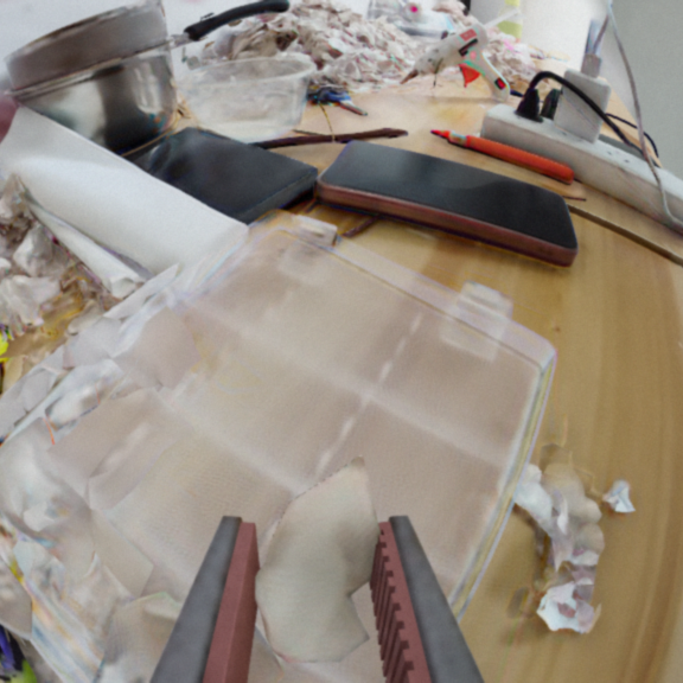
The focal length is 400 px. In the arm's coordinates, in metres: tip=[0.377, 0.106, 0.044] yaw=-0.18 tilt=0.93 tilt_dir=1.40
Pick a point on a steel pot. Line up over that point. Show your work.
Steel pot: pixel (140, 30)
Spot straight below the gripper: (316, 573)
Offset right in the picture ≈ -0.132 m
Offset up in the picture ≈ 0.313 m
Picture right, in the arm's axes = (cos(yaw), sin(yaw)) = (cos(-0.18), sin(-0.18)) = (0.984, -0.179)
Picture up, in the arm's axes = (-sin(yaw), cos(yaw)) = (0.179, 0.984)
Move = offset right × picture right + offset up × picture up = -0.132 × (0.984, -0.179) + 0.313 × (0.179, 0.984) = (-0.074, 0.332) m
Goal = tip + move = (0.377, 0.106) + (-0.074, 0.332) = (0.303, 0.438) m
Distance to move = √((-0.074)² + 0.332²) = 0.340 m
Lined up before the move (within 0.02 m)? 0.340 ≥ 0.02, so no
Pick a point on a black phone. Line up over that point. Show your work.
Black phone: pixel (426, 182)
Spot straight below the gripper: (316, 573)
Offset right in the picture ≈ 0.068 m
Offset up in the picture ≈ 0.205 m
Picture right, in the arm's axes = (cos(yaw), sin(yaw)) = (cos(-0.18), sin(-0.18)) = (0.984, -0.179)
Picture up, in the arm's axes = (-sin(yaw), cos(yaw)) = (0.179, 0.984)
Move = offset right × picture right + offset up × picture up = 0.068 × (0.984, -0.179) + 0.205 × (0.179, 0.984) = (0.104, 0.190) m
Goal = tip + move = (0.377, 0.106) + (0.104, 0.190) = (0.481, 0.296) m
Distance to move = √(0.104² + 0.190²) = 0.217 m
Lined up before the move (within 0.02 m)? 0.217 ≥ 0.02, so no
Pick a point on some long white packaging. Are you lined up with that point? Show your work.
Long white packaging: pixel (108, 208)
Spot straight below the gripper: (316, 573)
Offset right in the picture ≈ -0.110 m
Offset up in the picture ≈ 0.162 m
Picture right, in the arm's axes = (cos(yaw), sin(yaw)) = (cos(-0.18), sin(-0.18)) = (0.984, -0.179)
Picture up, in the arm's axes = (-sin(yaw), cos(yaw)) = (0.179, 0.984)
Move = offset right × picture right + offset up × picture up = -0.110 × (0.984, -0.179) + 0.162 × (0.179, 0.984) = (-0.079, 0.179) m
Goal = tip + move = (0.377, 0.106) + (-0.079, 0.179) = (0.298, 0.285) m
Distance to move = √((-0.079)² + 0.179²) = 0.196 m
Lined up (within 0.02 m)? 0.196 ≥ 0.02, so no
